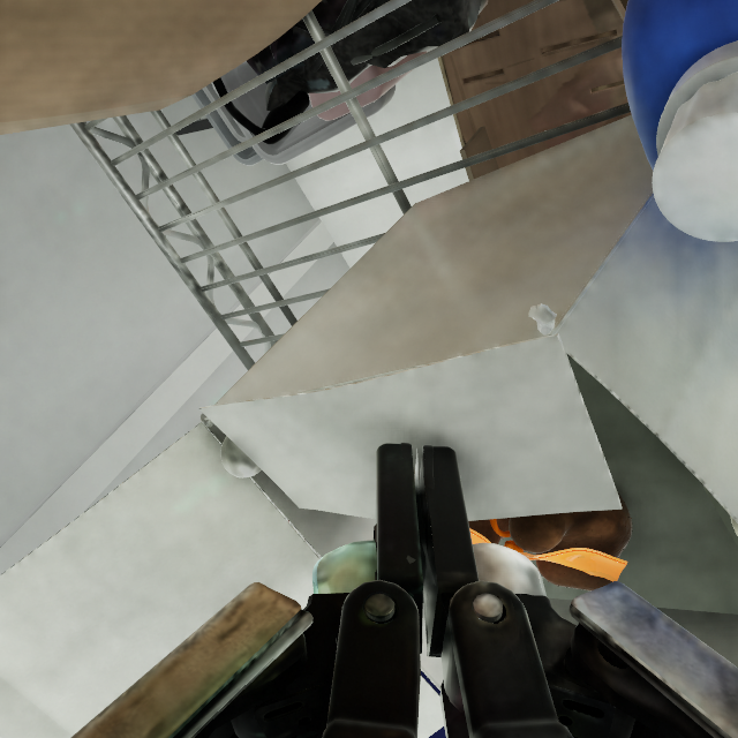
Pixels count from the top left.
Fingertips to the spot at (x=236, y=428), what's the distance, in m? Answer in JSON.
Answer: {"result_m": 0.062}
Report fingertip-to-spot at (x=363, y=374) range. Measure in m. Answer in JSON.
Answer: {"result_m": 0.026}
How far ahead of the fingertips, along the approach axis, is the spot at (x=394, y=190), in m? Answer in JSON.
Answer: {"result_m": 0.163}
